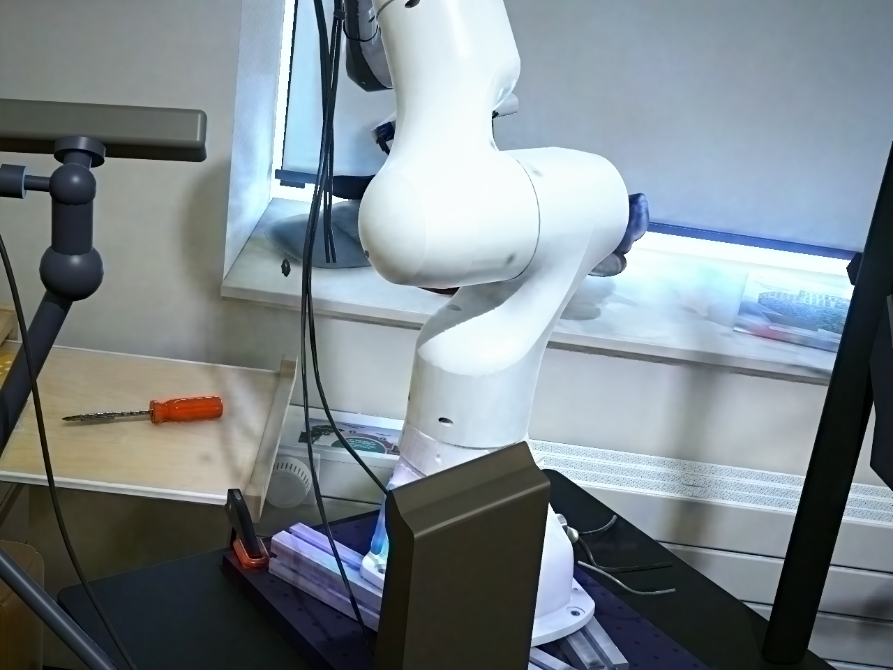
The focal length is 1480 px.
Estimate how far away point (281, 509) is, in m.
1.994
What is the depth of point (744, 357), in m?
1.988
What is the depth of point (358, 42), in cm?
171.1
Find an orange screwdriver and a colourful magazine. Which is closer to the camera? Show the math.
Orange screwdriver: pixel (206, 407), depth ≈ 178.9 cm
Colourful magazine: pixel (783, 311), depth ≈ 216.0 cm
Depths: 178.9 < 216.0
Closer to the camera: orange screwdriver
